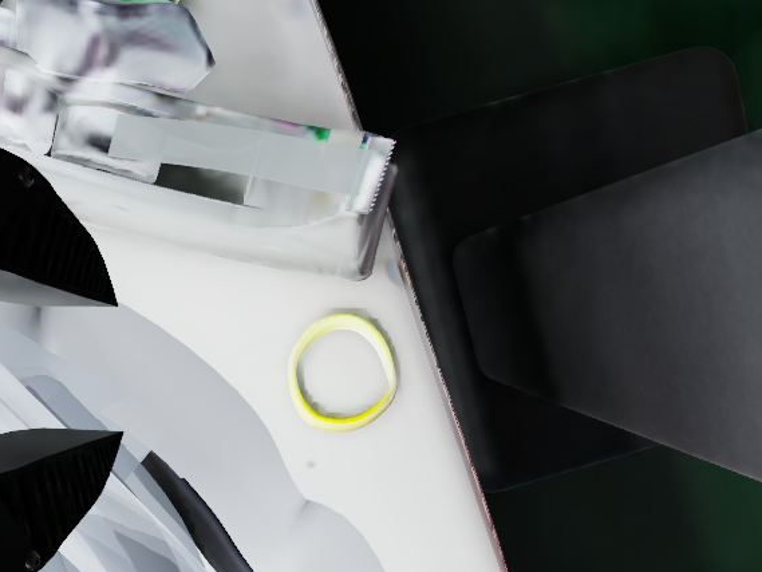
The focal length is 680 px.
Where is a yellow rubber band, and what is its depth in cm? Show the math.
Position in the image: (386, 399)
Endpoints: (326, 315), (354, 429)
Apparent size = √((354 − 326)² + (429 − 315)²) = 117 px
Real size ≈ 6.5 cm
Distance from the camera = focal length × real size / apparent size = 680 × 6.5 / 117 = 37.8 cm
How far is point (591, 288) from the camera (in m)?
0.46
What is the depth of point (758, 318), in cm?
30.3
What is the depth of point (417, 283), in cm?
83.5
